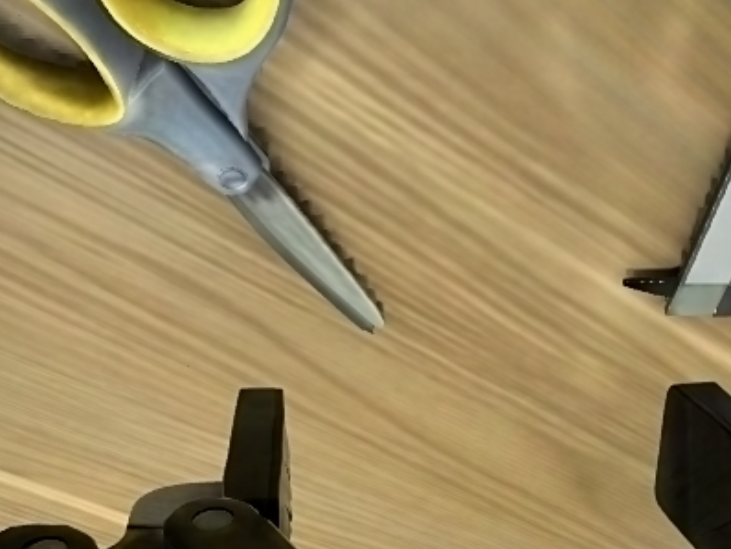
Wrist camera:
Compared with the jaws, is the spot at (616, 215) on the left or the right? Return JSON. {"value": "right"}
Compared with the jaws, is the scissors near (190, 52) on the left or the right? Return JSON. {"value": "left"}
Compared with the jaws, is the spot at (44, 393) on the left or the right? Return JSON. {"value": "left"}
